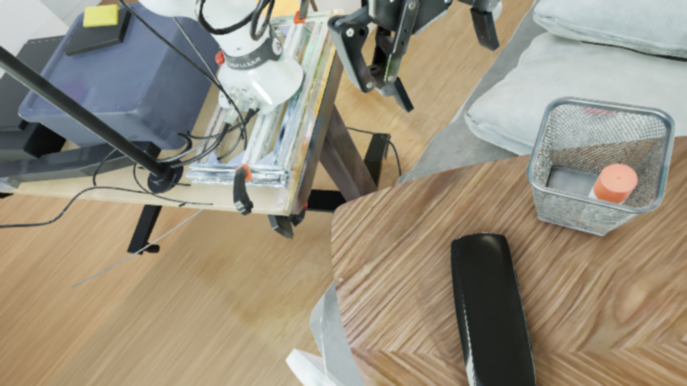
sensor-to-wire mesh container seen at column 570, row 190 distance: 0.442 metres
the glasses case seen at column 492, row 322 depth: 0.381 metres
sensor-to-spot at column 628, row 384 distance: 0.362 metres
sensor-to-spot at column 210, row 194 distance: 0.942 metres
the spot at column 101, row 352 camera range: 1.755 metres
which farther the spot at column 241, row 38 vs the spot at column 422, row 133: the spot at column 422, row 133
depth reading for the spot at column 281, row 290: 1.614 metres
